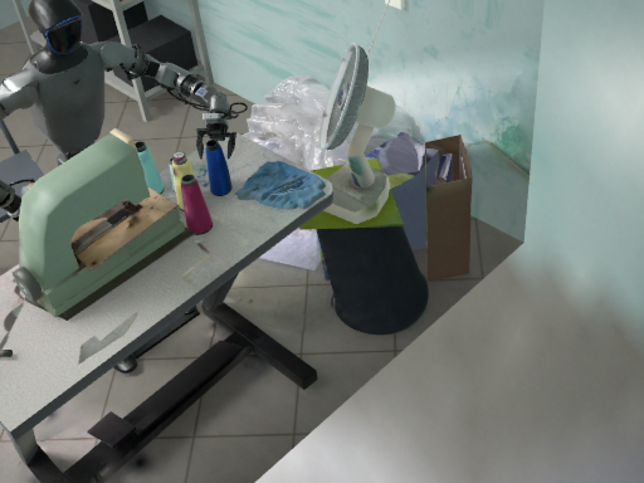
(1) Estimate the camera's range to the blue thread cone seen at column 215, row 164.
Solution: 8.0 feet
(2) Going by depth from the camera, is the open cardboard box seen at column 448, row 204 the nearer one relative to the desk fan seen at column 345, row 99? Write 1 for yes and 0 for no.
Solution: 0
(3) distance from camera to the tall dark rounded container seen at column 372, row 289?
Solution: 9.4 feet
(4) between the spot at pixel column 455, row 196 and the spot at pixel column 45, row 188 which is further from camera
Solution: the spot at pixel column 455, row 196
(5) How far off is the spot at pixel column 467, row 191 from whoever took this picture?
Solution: 9.5 feet
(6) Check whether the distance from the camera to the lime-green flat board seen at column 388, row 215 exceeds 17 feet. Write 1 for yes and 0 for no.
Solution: 0
